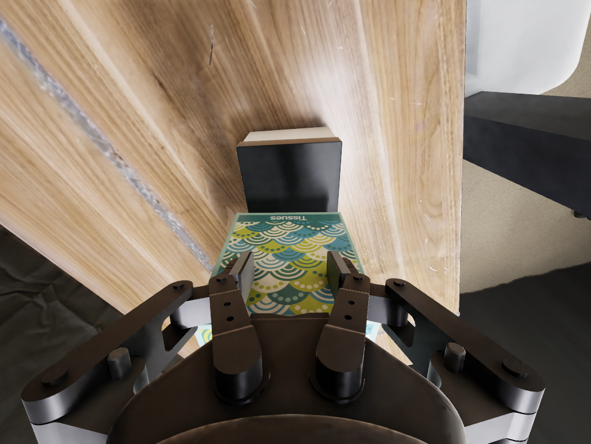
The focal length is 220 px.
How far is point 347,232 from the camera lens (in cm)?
20.4

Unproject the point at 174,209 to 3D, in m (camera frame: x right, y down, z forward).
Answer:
(-0.200, -0.021, 0.365)

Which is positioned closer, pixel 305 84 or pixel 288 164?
pixel 288 164

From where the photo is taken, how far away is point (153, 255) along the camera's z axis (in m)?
0.418

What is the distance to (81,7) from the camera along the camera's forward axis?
0.232 m

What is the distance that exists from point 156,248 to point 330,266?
0.387 metres

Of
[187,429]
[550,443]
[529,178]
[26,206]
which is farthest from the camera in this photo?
[550,443]

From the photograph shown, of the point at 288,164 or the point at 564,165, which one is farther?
the point at 564,165

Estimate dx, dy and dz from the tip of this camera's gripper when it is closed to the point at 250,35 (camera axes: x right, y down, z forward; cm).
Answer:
(-4.7, -23.9, 9.4)

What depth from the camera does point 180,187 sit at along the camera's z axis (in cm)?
34.5

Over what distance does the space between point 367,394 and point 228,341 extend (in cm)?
3.8

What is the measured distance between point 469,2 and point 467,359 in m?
0.972

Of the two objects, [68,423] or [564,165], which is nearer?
[68,423]

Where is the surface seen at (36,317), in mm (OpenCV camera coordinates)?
(-441, 163, 377)

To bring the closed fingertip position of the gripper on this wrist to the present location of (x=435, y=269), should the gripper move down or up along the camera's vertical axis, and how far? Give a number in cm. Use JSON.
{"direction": "down", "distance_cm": 6.8}

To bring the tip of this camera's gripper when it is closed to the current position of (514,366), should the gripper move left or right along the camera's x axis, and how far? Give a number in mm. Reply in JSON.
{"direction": "right", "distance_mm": 63}

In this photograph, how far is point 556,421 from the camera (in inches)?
46.06

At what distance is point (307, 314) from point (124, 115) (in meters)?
0.350

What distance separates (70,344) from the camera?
1.345ft

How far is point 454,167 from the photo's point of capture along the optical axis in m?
0.338

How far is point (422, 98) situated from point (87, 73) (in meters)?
0.413

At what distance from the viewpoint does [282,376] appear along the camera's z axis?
0.060m

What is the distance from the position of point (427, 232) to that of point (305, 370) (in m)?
0.418

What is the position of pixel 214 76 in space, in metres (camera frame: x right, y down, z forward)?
(-0.098, -0.176, 0.267)

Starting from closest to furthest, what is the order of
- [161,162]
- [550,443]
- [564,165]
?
[161,162]
[564,165]
[550,443]

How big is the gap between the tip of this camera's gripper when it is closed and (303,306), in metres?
0.029

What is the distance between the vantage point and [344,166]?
0.332 meters
